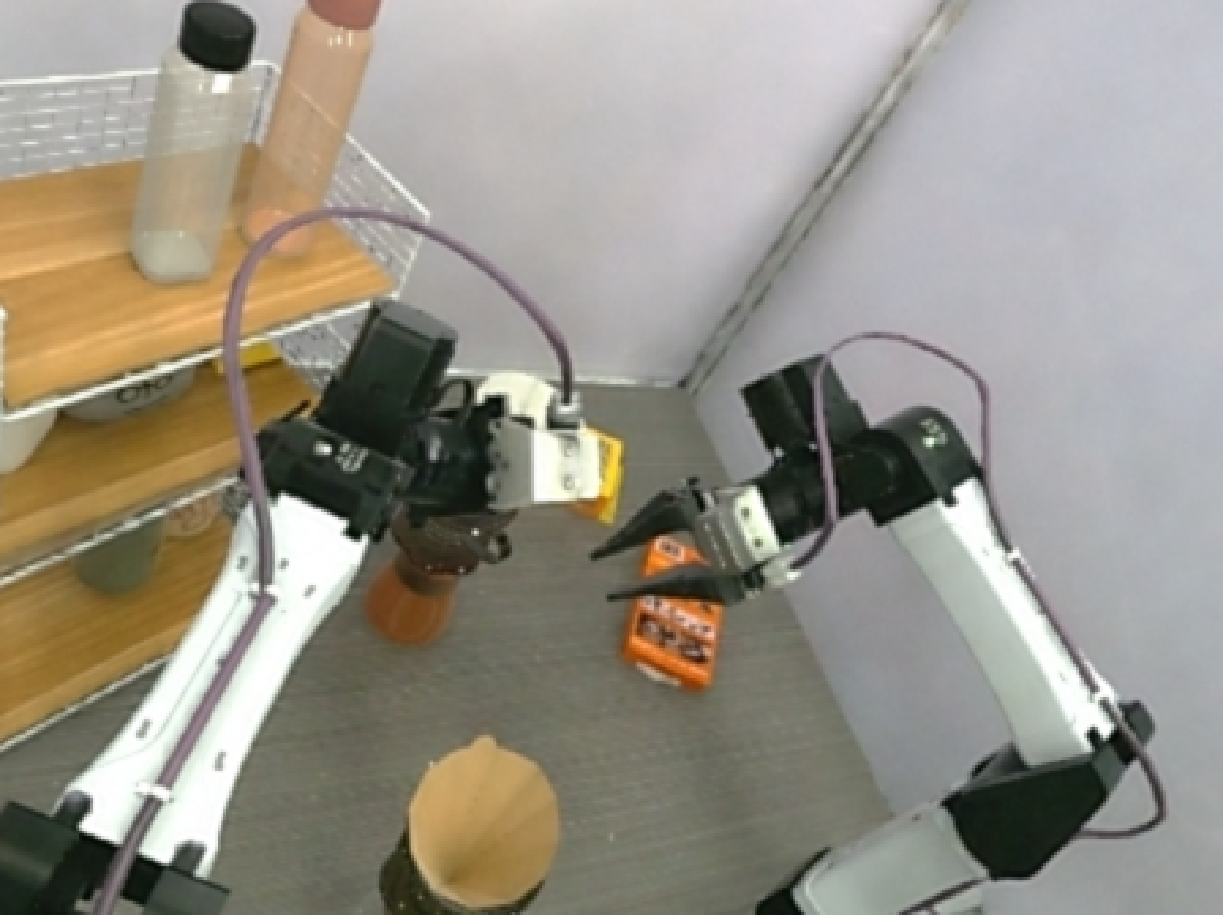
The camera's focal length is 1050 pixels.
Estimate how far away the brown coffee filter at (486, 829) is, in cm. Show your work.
Actual span: about 10.3 cm
Edge pixels: (446, 757), (522, 895)
Apparent span = sqrt((522 - 446)^2 + (895 - 757)^2) = 158 px
Distance = focal length * actual span / apparent span = 1050 * 10.3 / 158 = 68.4 cm
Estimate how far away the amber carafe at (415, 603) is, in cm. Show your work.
Actual span: about 8.6 cm
Edge pixels: (370, 582), (448, 618)
Apparent span = sqrt((448 - 370)^2 + (618 - 582)^2) = 86 px
Distance = focal length * actual span / apparent span = 1050 * 8.6 / 86 = 105.0 cm
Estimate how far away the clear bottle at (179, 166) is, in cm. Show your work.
Actual span: about 5.4 cm
Edge pixels: (144, 159), (234, 177)
Apparent span = sqrt((234 - 144)^2 + (177 - 159)^2) = 92 px
Distance = focal length * actual span / apparent span = 1050 * 5.4 / 92 = 61.6 cm
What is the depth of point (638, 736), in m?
1.090
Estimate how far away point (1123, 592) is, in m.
1.003
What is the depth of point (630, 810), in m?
1.027
